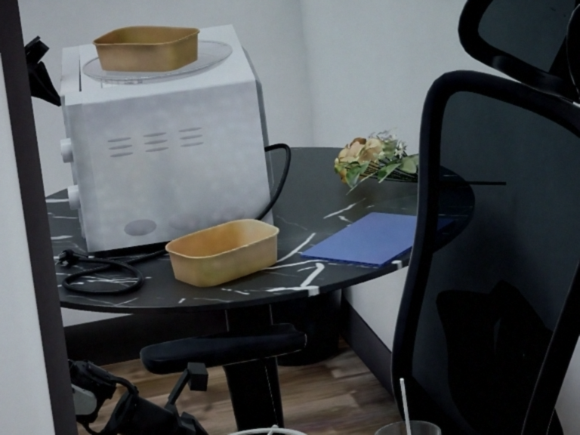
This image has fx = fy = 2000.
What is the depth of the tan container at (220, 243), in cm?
300.9
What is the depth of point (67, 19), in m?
4.425
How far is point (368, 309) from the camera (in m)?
4.404
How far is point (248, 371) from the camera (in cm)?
291.2
